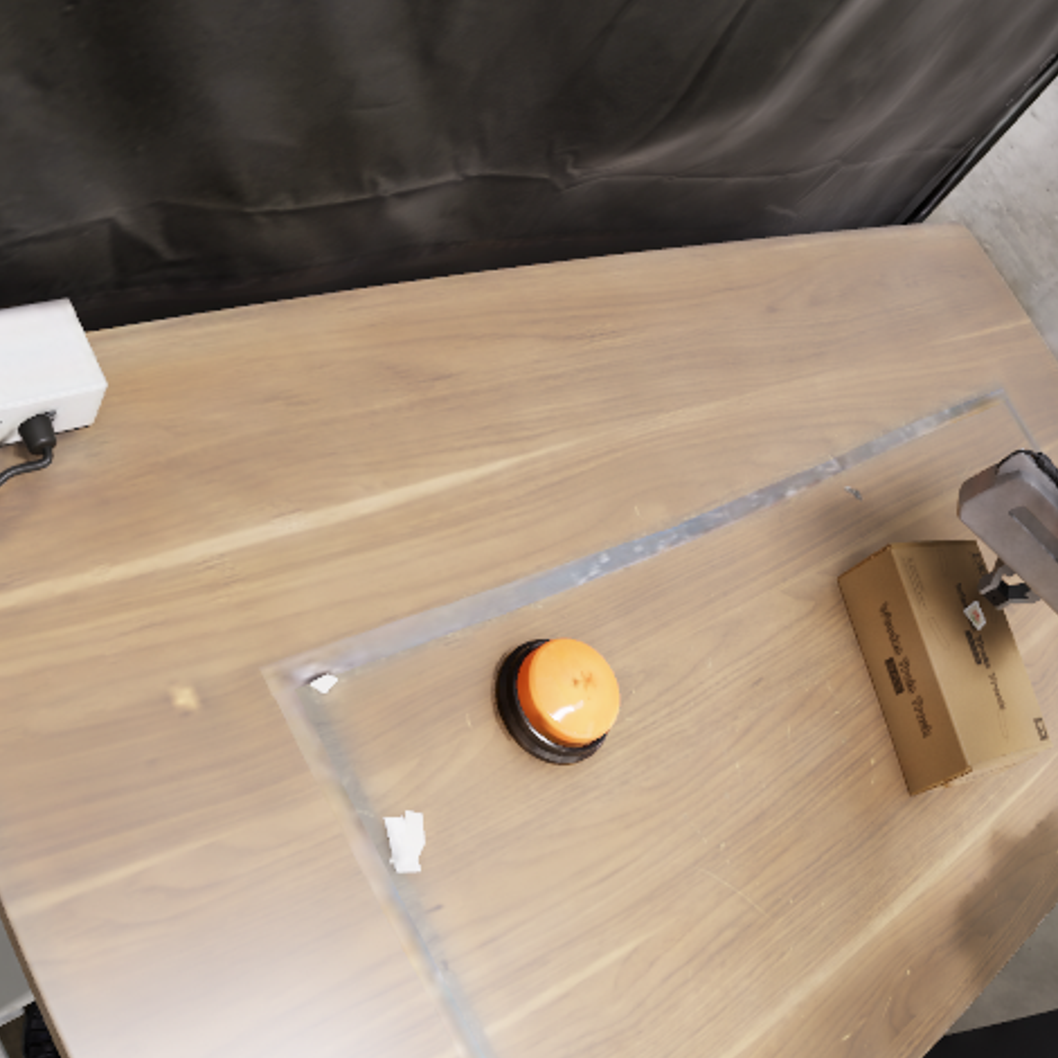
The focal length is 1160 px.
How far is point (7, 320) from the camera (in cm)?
67.8
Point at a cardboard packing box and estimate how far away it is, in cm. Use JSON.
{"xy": [901, 613], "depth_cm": 89.7}
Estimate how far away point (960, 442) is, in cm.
117.8
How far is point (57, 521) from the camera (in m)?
0.680
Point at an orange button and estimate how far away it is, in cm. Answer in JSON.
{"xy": [577, 696], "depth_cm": 72.7}
